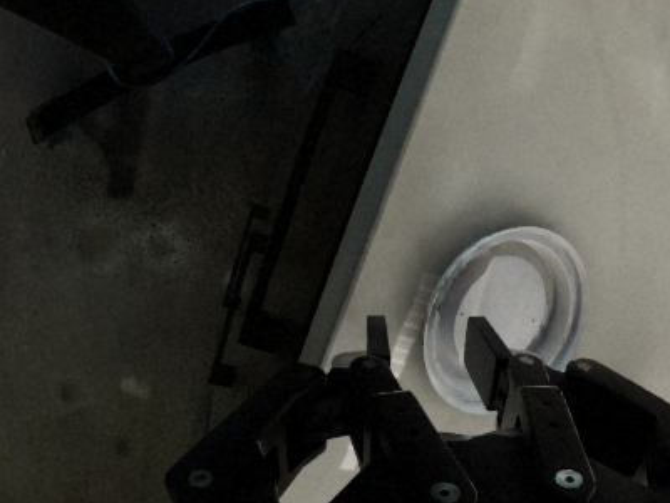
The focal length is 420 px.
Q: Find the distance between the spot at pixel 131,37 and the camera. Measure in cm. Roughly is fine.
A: Around 53cm.
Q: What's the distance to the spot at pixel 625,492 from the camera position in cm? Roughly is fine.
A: Roughly 6cm.
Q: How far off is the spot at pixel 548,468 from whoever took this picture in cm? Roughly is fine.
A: Estimated at 7cm.
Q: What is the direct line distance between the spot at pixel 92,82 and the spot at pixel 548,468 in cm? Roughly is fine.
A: Somewhere around 96cm.
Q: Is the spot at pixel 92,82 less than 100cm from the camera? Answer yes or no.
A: yes
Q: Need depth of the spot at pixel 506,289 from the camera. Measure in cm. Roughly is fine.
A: It's 19cm away.
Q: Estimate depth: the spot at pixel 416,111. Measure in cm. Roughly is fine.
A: About 17cm from the camera.
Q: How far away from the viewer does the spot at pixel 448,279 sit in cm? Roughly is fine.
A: Somewhere near 17cm.
